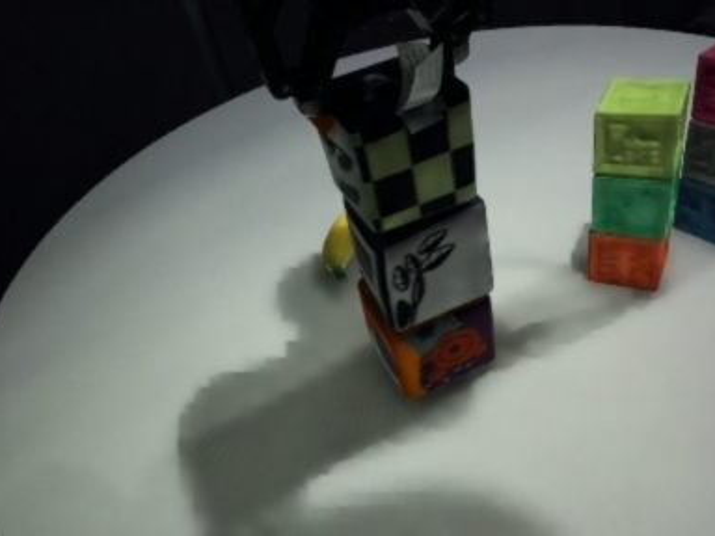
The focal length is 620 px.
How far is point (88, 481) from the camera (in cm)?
49.9
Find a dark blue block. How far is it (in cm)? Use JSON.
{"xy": [710, 209], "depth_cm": 51.7}
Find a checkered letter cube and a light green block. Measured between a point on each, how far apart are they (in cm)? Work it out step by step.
Checkered letter cube: pixel (423, 123), depth ~ 33.5 cm
Light green block: pixel (641, 107), depth ~ 43.2 cm
Difference across the image ~ 17.2 cm
Depth difference = 43.2 - 33.5 = 9.7 cm
Total distance = sqrt(difference across the image**2 + depth difference**2) = sqrt(17.2**2 + 9.7**2) = 19.7 cm
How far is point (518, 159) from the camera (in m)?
0.71
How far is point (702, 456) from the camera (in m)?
0.39
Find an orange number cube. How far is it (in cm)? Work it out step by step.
Location: (449, 358)
Opposite edges: (370, 337), (495, 337)
Apparent size = 495 - 370 = 125 px
True size ~ 9.6 cm
Distance = focal length * true size / apparent size = 620 * 9.6 / 125 = 47.6 cm
